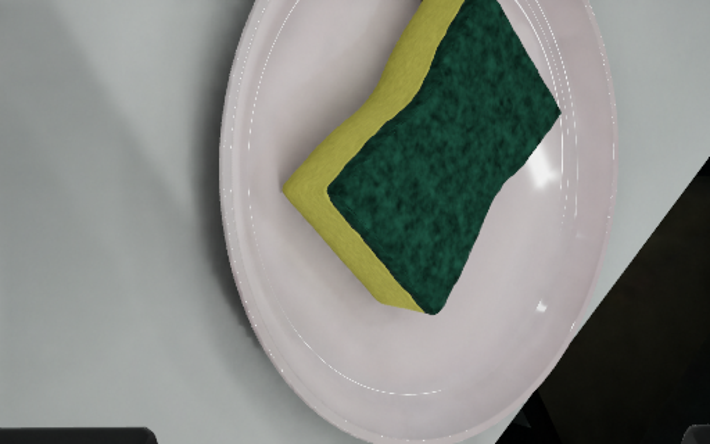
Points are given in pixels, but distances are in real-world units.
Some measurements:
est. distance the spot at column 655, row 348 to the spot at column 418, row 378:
894 millimeters
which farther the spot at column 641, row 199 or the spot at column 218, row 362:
the spot at column 641, row 199
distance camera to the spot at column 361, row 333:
273 millimeters
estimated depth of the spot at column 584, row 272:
337 millimeters
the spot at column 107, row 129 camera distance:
216 millimeters
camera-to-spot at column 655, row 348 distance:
1099 millimeters
